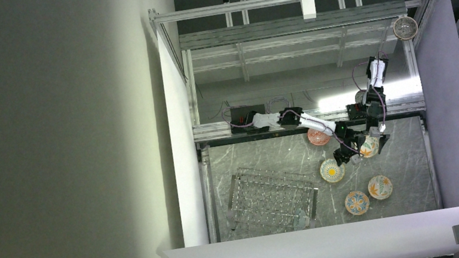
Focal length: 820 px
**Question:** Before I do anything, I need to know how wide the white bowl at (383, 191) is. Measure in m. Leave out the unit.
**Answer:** 0.12

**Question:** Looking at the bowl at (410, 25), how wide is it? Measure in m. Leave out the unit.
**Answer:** 0.12

